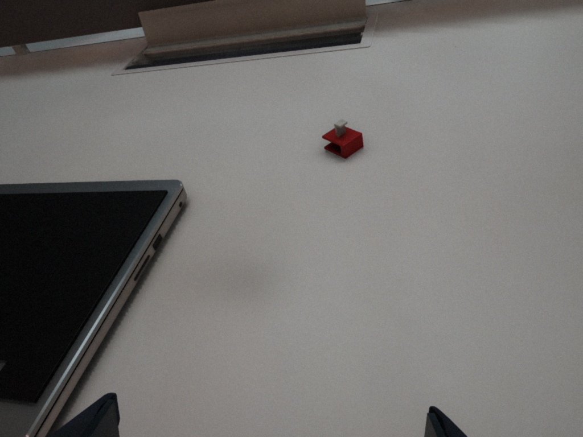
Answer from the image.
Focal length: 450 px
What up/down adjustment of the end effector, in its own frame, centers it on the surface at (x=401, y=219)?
The TCP, moving up or down in the gripper frame to center on the surface at (x=401, y=219), needs to go 0.036 meters down.
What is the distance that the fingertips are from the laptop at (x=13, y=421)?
About 0.222 meters straight-line.
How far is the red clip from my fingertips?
It measures 0.326 meters.
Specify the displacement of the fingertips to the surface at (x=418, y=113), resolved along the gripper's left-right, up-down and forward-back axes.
The fingertips need to go 0.111 meters right, 0.027 meters up and 0.373 meters forward.
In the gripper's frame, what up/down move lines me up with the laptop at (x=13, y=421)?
The up/down offset of the laptop at (x=13, y=421) from the tool axis, in the end effector's frame, is 0.112 meters down.
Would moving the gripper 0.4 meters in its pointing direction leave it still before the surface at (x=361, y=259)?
no
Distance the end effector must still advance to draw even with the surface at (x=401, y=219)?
0.240 meters forward.
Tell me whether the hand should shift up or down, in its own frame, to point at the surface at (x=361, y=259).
In the end effector's frame, the vertical direction toward the surface at (x=361, y=259) is down.
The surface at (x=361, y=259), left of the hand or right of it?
For the surface at (x=361, y=259), it's right.
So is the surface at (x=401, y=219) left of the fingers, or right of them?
It's right for the surface at (x=401, y=219).
